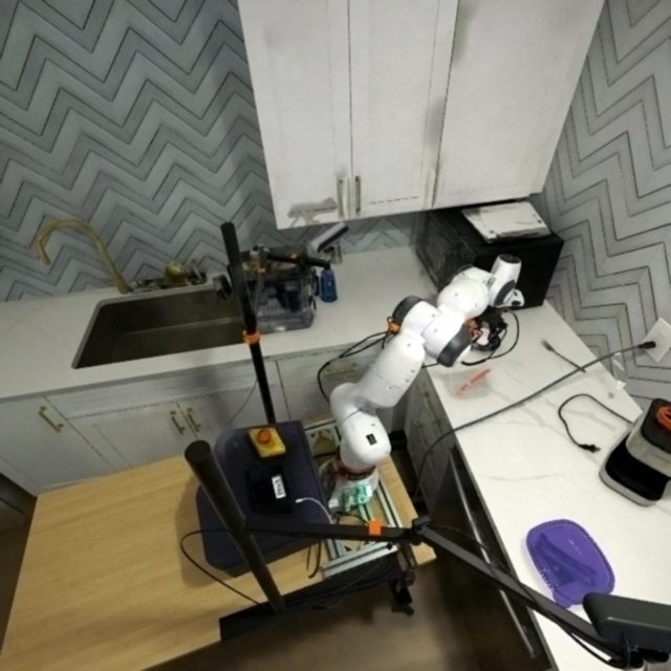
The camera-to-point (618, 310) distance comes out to 1.3 metres.
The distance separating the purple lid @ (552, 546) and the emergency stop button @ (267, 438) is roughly 0.8 metres.
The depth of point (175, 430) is 1.8 metres.
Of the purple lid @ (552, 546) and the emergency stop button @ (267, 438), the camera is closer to the purple lid.
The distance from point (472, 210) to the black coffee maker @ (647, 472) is 1.1 metres.
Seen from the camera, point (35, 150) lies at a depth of 1.5 metres.
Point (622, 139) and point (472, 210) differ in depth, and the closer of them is point (622, 139).
